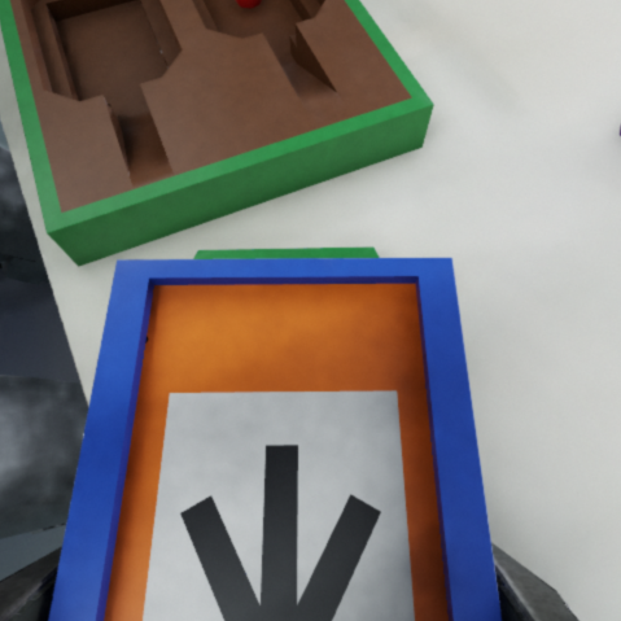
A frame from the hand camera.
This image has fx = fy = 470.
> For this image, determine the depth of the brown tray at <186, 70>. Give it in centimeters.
I'd estimate 18.0 cm.
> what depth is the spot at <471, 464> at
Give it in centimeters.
Somewhere near 8.1 cm.
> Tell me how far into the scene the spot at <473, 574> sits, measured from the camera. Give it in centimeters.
The camera is 7.4 cm from the spot at <473, 574>.
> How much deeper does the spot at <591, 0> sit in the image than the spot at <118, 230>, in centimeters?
It's 6.3 cm deeper.
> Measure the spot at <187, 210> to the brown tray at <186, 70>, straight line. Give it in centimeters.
approx 5.7 cm
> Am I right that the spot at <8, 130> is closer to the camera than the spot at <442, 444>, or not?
nope
